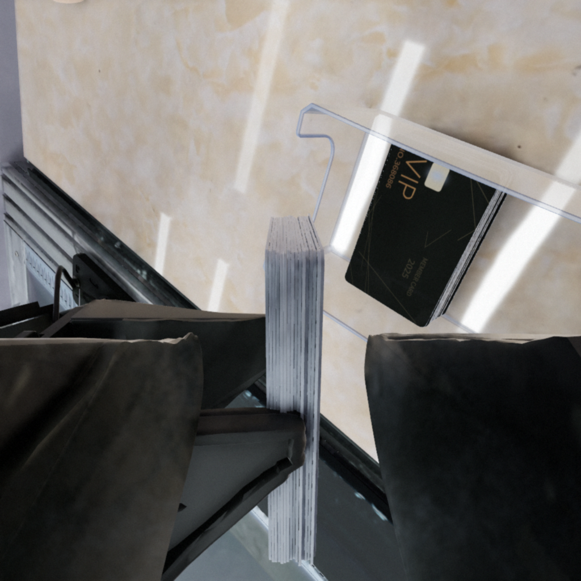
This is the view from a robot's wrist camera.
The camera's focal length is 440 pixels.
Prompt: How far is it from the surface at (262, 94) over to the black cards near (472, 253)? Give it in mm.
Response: 172mm.

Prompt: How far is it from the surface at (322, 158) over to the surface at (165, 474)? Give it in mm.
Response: 243mm.

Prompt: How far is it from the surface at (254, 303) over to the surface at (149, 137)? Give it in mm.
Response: 174mm.

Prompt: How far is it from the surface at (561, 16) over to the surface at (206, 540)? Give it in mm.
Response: 233mm.

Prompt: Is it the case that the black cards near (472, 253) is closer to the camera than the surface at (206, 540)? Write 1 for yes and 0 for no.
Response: 0

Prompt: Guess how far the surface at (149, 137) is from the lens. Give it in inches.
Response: 15.0in.

